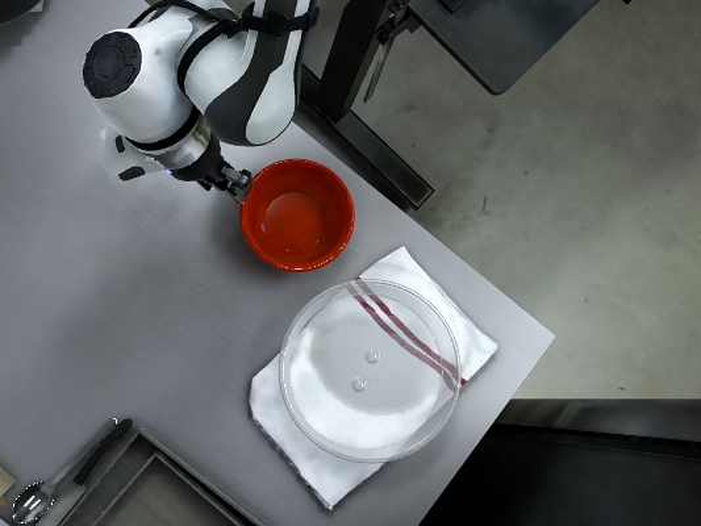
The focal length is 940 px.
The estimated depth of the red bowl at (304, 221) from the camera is 4.5 feet.
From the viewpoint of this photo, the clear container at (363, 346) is 4.5 feet away.
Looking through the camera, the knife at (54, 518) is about 4.2 feet away.
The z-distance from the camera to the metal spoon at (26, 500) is 4.2 feet.
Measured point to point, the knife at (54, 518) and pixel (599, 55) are 6.1 feet apart.
